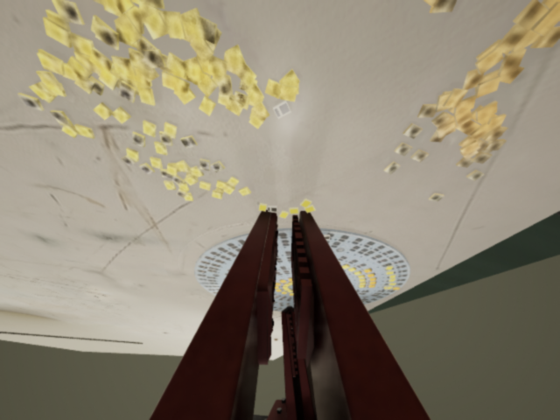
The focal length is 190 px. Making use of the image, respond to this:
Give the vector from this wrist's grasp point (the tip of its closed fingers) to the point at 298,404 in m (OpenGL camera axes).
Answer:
(0.012, -0.134, -0.061)

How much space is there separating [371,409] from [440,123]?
0.06 m

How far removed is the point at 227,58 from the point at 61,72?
0.04 metres

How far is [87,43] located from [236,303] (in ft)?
0.19

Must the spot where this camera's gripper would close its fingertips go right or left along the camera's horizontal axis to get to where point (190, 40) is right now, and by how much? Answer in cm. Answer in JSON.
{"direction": "left", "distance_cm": 2.0}

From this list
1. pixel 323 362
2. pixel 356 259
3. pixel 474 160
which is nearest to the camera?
pixel 323 362

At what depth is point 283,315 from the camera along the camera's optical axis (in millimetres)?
152

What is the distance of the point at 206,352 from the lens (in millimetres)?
23

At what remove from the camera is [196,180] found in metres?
0.06

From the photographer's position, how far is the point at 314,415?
130mm

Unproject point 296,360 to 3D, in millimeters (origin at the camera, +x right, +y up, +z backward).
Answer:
(12, -114, -142)

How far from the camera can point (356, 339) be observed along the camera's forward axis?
0.03 metres

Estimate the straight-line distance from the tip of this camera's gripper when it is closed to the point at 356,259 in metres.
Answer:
0.05

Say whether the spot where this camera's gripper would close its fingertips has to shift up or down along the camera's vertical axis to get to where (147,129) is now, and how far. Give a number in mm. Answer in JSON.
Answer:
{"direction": "up", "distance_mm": 32}

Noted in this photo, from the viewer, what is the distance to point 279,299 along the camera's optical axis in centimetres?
15.7

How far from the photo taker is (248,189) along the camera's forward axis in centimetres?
6.5

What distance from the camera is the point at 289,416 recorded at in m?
0.13

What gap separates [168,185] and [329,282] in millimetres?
60

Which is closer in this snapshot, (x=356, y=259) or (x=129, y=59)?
(x=129, y=59)

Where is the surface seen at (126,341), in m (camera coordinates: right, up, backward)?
(-0.357, -0.306, -0.436)

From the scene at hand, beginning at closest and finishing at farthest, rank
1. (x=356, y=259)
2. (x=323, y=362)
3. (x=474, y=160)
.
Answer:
1. (x=323, y=362)
2. (x=474, y=160)
3. (x=356, y=259)

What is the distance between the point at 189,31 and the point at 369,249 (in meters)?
0.10

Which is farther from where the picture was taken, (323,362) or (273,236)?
(273,236)

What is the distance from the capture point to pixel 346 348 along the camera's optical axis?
2.4 cm

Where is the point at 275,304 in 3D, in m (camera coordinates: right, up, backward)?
(-0.004, -0.084, -0.167)

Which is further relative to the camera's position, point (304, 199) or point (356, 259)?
point (356, 259)

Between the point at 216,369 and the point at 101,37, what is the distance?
60 mm
